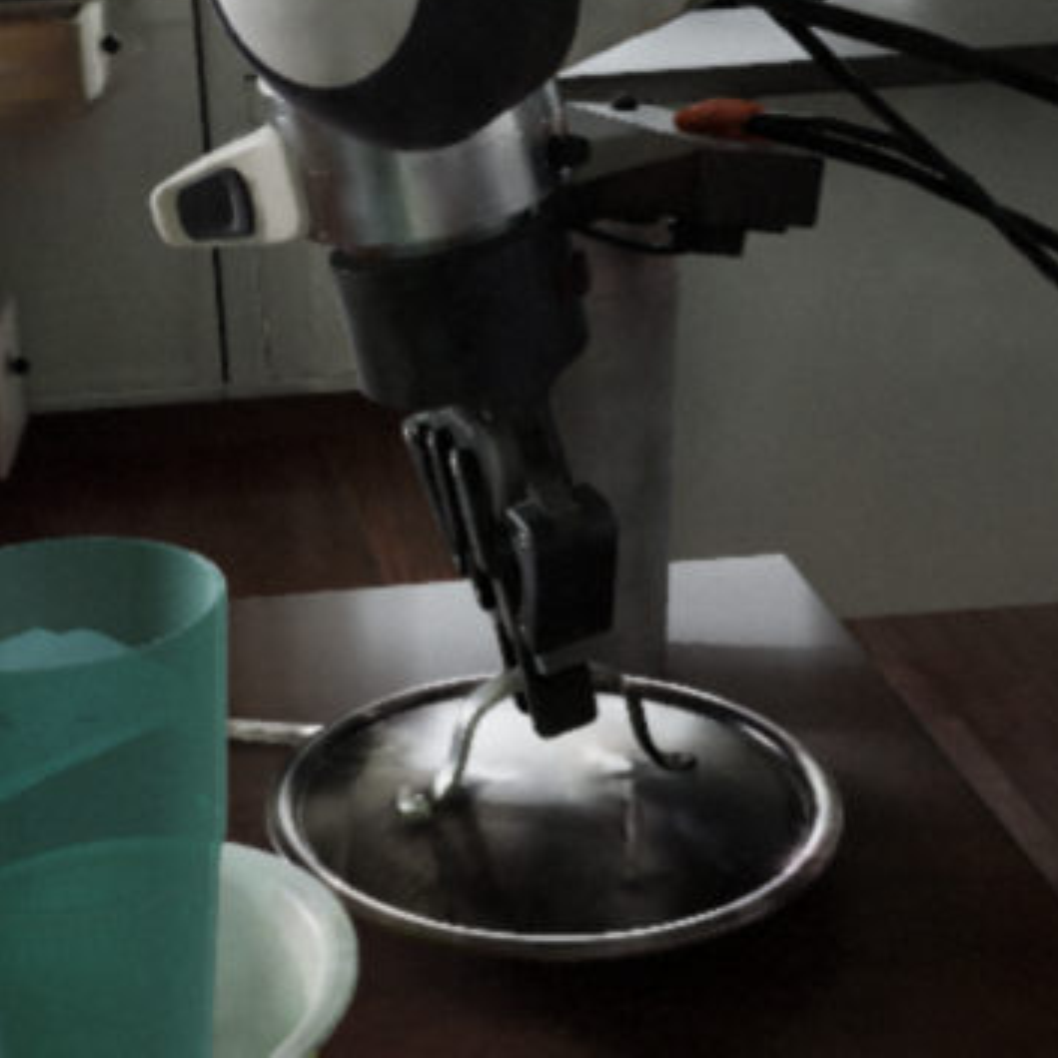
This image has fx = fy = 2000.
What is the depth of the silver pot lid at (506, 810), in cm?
66.4
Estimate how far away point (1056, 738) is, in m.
2.36
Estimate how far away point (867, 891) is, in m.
0.65
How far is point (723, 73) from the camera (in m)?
1.71
